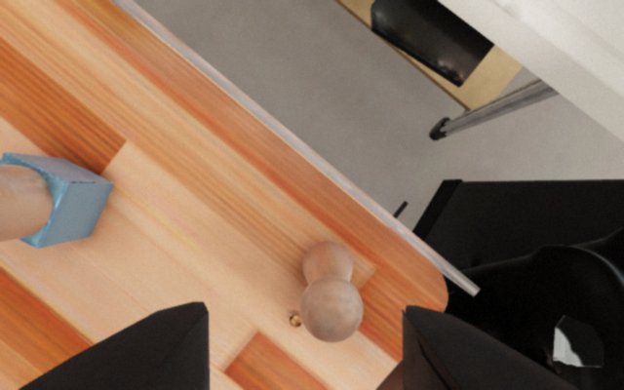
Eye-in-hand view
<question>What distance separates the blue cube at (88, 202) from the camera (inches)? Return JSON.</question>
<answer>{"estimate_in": 5.4}</answer>
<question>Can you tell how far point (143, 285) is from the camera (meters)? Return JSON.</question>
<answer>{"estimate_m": 0.151}</answer>
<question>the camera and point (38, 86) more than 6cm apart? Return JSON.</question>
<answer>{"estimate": true}</answer>
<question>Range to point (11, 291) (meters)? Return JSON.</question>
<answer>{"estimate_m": 0.153}</answer>
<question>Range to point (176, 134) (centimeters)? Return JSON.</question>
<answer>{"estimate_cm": 14.8}</answer>
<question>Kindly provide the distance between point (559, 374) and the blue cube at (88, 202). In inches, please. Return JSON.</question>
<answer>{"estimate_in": 11.5}</answer>
